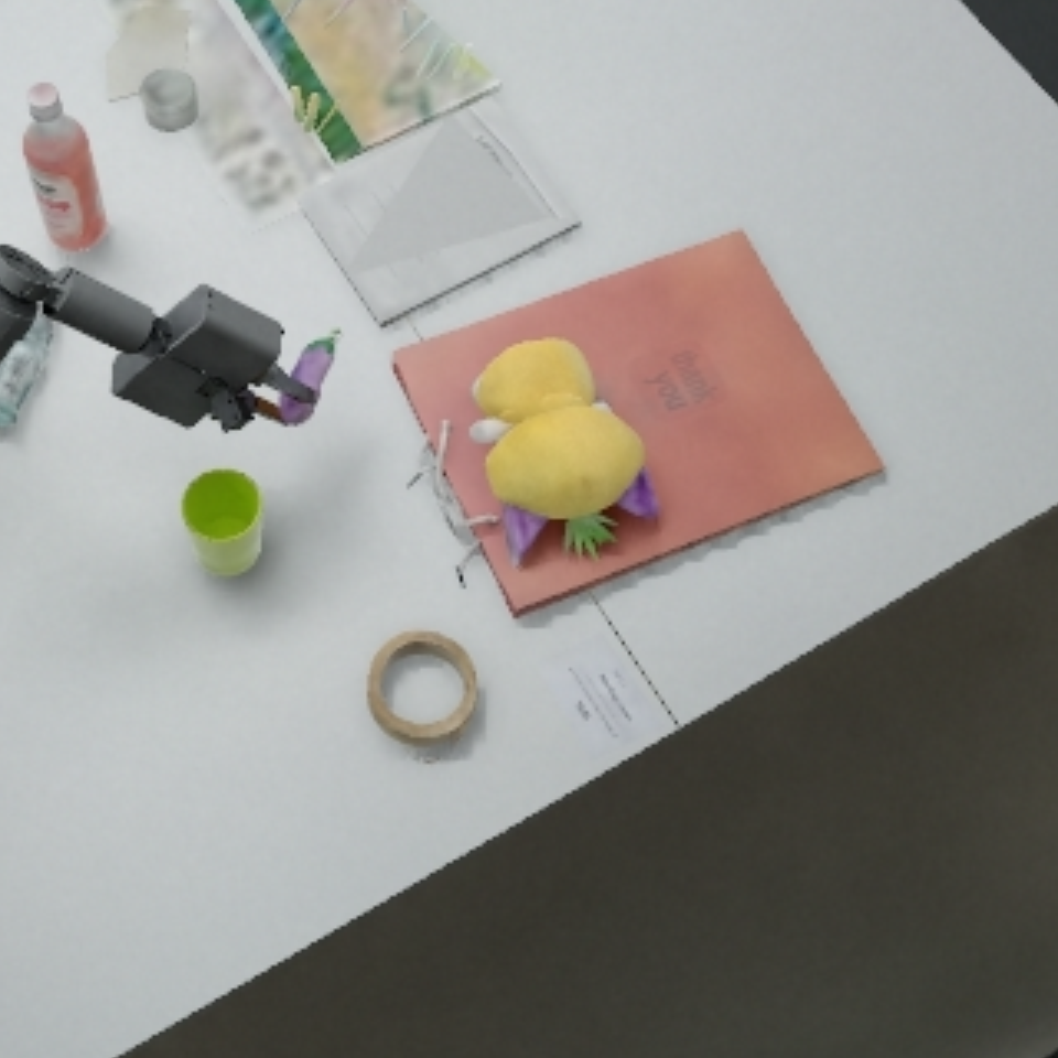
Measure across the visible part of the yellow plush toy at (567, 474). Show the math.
Actual size ≈ 20.6 cm
Endpoints: (525, 342), (592, 554)
Size in the image = √((592 − 525)² + (554 − 342)²) = 222 px
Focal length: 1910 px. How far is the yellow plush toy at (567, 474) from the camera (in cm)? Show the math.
Depth = focal length × actual size ÷ size in the image = 1910 × 20.6 ÷ 222 = 177.2 cm
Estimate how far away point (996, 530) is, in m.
1.822
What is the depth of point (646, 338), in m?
1.902
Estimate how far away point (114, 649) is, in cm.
173.8
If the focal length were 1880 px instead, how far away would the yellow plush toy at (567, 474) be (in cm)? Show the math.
Depth = focal length × actual size ÷ size in the image = 1880 × 20.6 ÷ 222 = 174.5 cm
